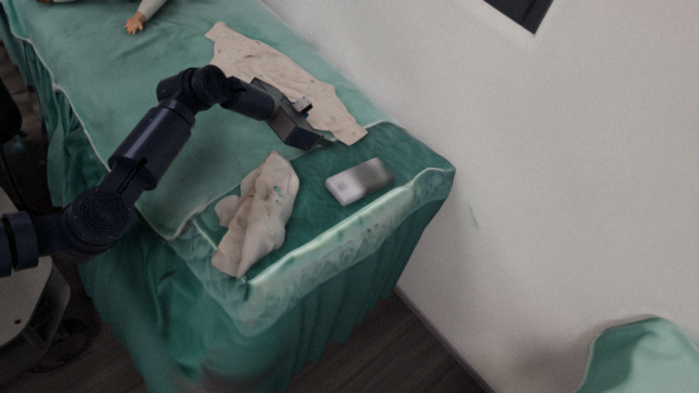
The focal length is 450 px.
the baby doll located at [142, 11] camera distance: 47.1 in.
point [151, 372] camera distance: 39.9 in.
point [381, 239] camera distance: 39.6 in.
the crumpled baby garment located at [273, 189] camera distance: 34.1 in.
